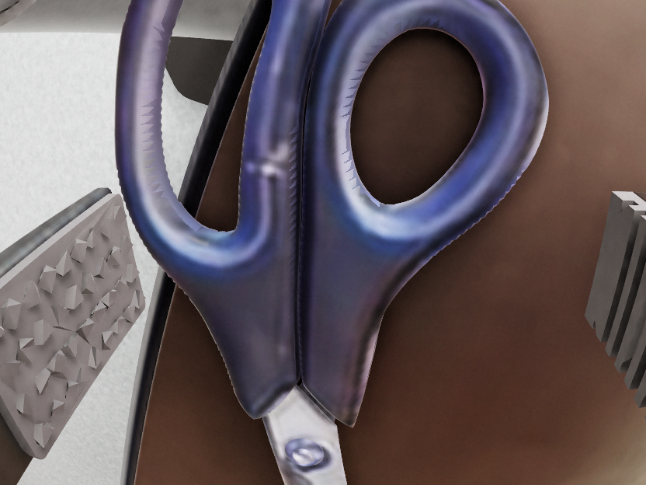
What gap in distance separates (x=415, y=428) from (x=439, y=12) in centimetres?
9.8

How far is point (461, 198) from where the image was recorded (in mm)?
79

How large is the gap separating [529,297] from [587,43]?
5.6 cm

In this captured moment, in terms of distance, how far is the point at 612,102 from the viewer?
0.258 feet

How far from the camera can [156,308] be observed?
108 millimetres

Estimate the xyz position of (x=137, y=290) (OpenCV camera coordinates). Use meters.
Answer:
(-0.033, 0.009, 0.079)

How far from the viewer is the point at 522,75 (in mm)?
70

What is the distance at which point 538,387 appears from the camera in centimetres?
10.6

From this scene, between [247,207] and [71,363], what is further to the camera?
[247,207]

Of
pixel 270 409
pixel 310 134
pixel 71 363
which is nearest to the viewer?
pixel 71 363

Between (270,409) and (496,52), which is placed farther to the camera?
(270,409)

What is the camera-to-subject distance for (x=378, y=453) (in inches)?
4.69

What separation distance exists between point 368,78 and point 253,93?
0.02m

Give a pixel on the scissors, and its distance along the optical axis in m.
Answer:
(258,267), 0.090 m

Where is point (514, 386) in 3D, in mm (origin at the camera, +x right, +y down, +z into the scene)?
(47, 37, 107)

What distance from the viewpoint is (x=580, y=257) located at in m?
0.09

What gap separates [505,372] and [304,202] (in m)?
0.07

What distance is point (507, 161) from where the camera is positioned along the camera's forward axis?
76 millimetres
